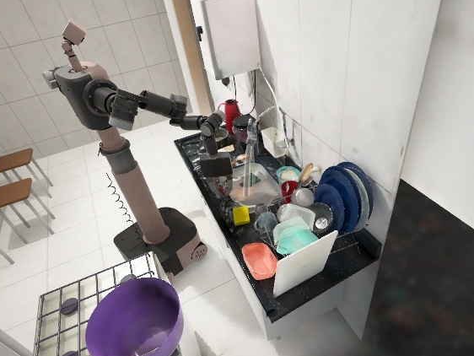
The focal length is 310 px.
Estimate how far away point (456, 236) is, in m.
2.20
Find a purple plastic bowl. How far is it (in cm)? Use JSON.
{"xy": [153, 313], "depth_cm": 114.9}
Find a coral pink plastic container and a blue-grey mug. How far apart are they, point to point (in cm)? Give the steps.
Coral pink plastic container: pixel (261, 256), depth ≈ 133.6 cm
Blue-grey mug: pixel (269, 215), depth ≈ 129.7 cm
Gap in the image plane ≈ 18.1 cm
Depth gap = 133.6 - 129.7 = 3.9 cm
Straight-line distance = √(gap in the image plane² + depth gap²) = √(18.1² + 3.9²) = 18.5 cm
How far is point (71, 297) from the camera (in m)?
1.31
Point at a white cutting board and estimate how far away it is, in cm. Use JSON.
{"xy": [290, 271], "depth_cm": 105.2}
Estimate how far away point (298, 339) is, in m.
1.80
